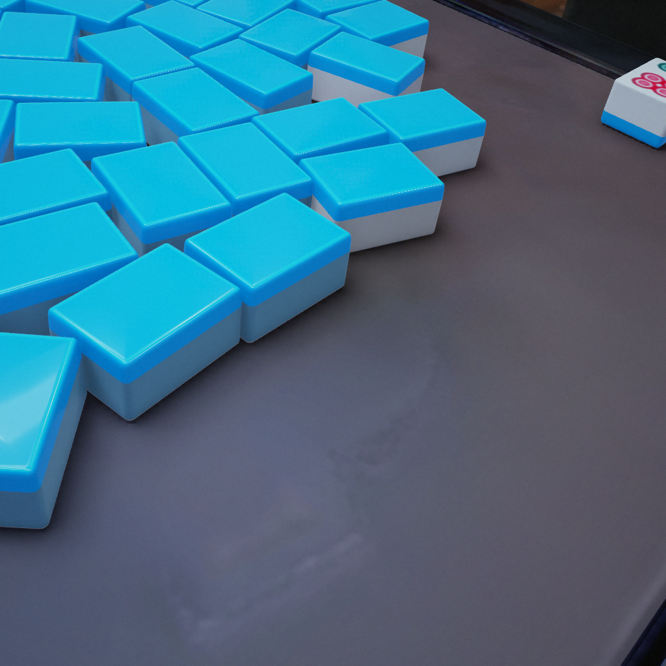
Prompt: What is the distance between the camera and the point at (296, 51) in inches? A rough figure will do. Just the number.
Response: 16

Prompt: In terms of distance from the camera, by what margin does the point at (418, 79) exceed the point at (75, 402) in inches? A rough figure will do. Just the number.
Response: 7

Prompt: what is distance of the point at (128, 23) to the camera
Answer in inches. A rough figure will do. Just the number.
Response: 16

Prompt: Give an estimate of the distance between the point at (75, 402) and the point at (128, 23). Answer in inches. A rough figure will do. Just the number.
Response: 10

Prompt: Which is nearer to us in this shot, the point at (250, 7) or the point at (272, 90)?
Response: point at (272, 90)

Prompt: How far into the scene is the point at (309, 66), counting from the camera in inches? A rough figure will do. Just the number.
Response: 16

